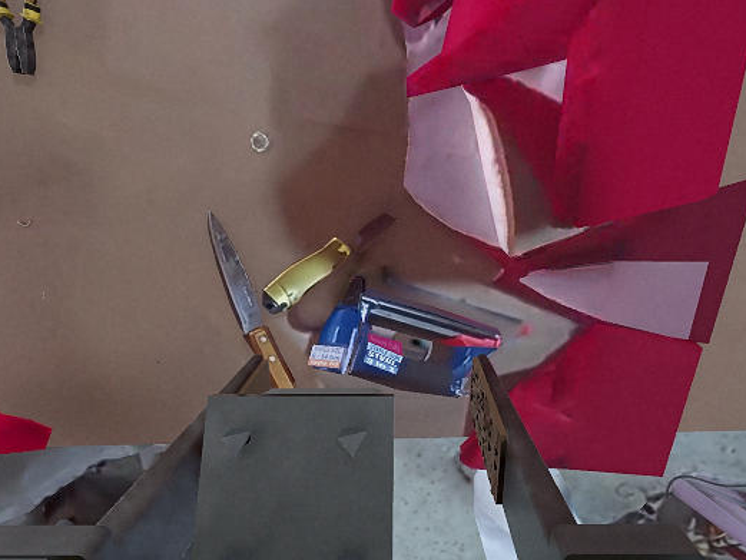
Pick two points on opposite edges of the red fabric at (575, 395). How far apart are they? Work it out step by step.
Physical span ≈ 23.7 cm
Edges: (515, 386), (682, 413)
Apparent span = sqrt((682 - 515)^2 + (413 - 386)^2) = 169 px
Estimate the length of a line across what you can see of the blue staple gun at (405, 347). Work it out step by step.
Physical span ≈ 12.7 cm
Edges: (389, 388), (424, 303)
Apparent span = sqrt((424 - 389)^2 + (388 - 303)^2) = 92 px
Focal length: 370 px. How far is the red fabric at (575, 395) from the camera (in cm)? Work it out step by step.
Distance = focal length * physical span / apparent span = 370 * 23.7 / 169 = 51.9 cm
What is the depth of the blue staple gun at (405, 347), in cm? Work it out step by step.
Distance = focal length * physical span / apparent span = 370 * 12.7 / 92 = 51.1 cm
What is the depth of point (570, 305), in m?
0.502
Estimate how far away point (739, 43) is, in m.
0.394
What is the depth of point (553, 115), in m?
0.428
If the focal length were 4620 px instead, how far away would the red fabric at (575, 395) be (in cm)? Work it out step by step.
Distance = focal length * physical span / apparent span = 4620 * 23.7 / 169 = 647.9 cm
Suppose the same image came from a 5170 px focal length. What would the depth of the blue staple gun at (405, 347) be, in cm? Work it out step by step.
Distance = focal length * physical span / apparent span = 5170 * 12.7 / 92 = 713.7 cm
